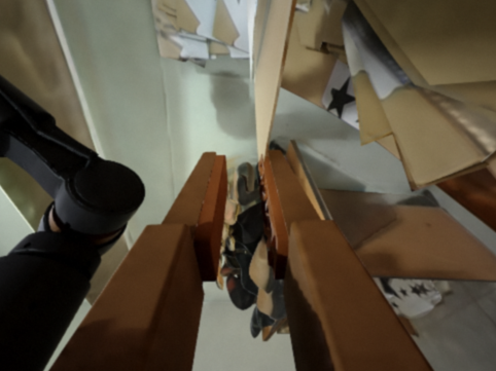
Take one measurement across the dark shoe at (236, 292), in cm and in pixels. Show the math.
Physical size ≈ 13.3 cm
Opposite edges: (226, 282), (250, 306)
Apparent size = √((250 − 226)² + (306 − 282)²) = 34 px
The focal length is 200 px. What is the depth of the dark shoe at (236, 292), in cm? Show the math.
Distance from the camera = focal length × physical size / apparent size = 200 × 13.3 / 34 = 78.2 cm
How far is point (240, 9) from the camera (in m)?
0.411
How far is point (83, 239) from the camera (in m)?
0.235
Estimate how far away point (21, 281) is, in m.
0.175
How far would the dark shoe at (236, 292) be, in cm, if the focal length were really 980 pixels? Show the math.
Distance from the camera = focal length × physical size / apparent size = 980 × 13.3 / 34 = 383.4 cm
